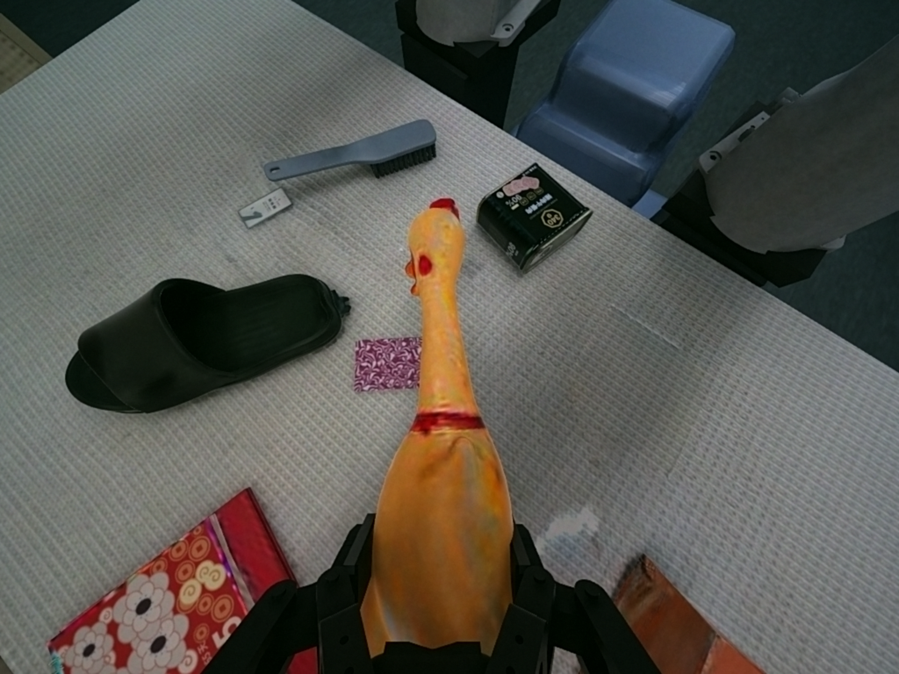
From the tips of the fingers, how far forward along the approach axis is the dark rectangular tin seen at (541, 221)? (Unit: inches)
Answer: Around 5.1in.
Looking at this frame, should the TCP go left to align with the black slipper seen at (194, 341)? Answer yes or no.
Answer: Yes.
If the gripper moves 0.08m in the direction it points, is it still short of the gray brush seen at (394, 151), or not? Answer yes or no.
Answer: Yes.
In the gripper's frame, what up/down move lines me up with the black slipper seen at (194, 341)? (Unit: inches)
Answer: Up by 4.2in.
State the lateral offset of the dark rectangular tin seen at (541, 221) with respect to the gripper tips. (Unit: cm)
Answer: Right by 10.5cm.
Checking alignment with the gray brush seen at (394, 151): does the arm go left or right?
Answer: Left.
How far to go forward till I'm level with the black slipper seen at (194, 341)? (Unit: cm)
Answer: Around 13.1cm.
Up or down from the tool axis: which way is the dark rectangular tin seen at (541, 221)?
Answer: Up.
